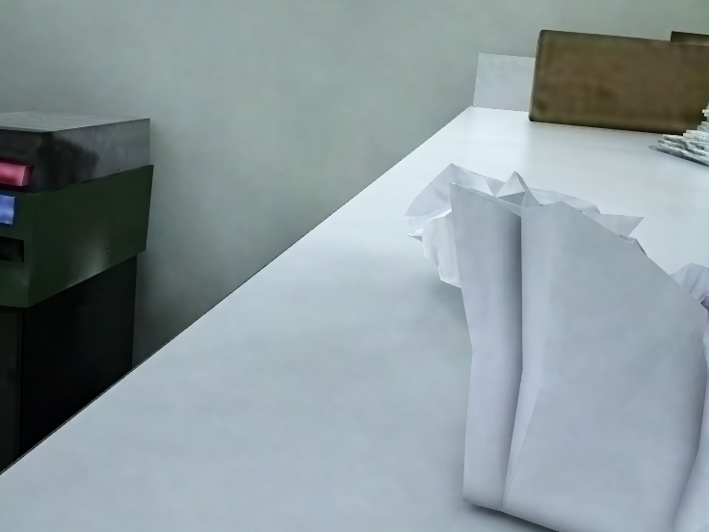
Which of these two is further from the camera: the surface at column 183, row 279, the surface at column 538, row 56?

The surface at column 183, row 279, by depth.

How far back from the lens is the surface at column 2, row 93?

Close to 1.96 metres.

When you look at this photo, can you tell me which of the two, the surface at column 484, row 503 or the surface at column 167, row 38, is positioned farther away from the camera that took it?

The more distant is the surface at column 167, row 38.

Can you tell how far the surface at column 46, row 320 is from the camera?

It's about 1.60 metres away.

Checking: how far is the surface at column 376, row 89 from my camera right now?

Looks like 1.83 metres.

